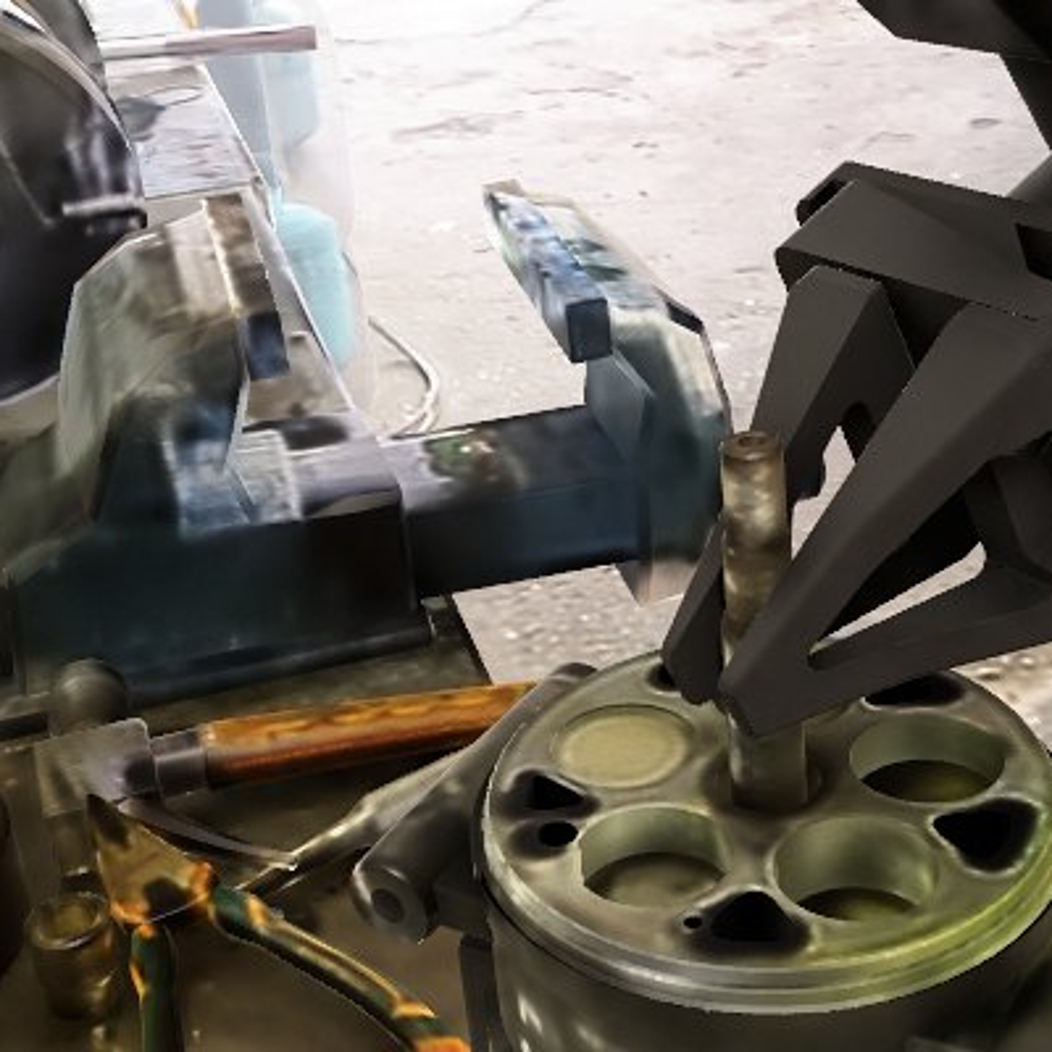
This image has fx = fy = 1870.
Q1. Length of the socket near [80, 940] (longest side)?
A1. Approx. 3.5 cm.

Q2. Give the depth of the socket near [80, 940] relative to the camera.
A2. Approx. 51.0 cm.

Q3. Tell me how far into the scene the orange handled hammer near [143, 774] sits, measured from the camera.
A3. Approx. 57.6 cm.

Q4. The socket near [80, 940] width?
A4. Approx. 2.4 cm.

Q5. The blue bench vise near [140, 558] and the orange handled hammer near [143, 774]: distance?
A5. Approx. 9.9 cm.

